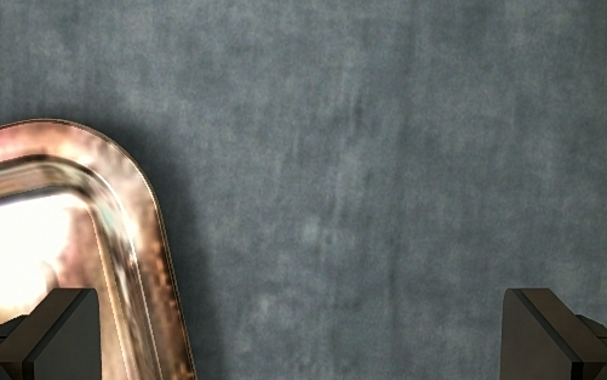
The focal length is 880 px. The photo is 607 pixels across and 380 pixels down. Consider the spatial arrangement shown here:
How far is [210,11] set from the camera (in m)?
0.260

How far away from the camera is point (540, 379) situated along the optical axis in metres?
0.131

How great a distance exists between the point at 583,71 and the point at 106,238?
0.153 metres

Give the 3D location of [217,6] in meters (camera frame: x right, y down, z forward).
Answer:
(-0.026, -0.054, 0.260)

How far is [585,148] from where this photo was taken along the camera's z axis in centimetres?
26.8

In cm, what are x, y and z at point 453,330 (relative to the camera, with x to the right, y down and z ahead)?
(4.7, 4.4, 27.7)

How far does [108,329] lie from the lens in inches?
10.77

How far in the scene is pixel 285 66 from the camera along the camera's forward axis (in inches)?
10.35

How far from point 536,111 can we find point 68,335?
176 millimetres

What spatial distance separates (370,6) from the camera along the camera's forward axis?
0.260 m

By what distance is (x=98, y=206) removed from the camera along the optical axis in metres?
0.265

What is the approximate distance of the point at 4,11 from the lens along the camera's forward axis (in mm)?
259

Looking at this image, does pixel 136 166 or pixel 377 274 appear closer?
pixel 136 166

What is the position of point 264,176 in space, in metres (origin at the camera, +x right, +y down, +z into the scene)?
(-0.012, -0.004, 0.268)

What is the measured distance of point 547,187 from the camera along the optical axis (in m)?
0.270

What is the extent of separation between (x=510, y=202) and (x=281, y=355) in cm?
8.6

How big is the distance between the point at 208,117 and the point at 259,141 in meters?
0.017

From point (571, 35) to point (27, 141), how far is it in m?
0.163

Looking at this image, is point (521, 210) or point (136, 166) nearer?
point (136, 166)

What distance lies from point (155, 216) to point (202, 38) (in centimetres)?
5.5
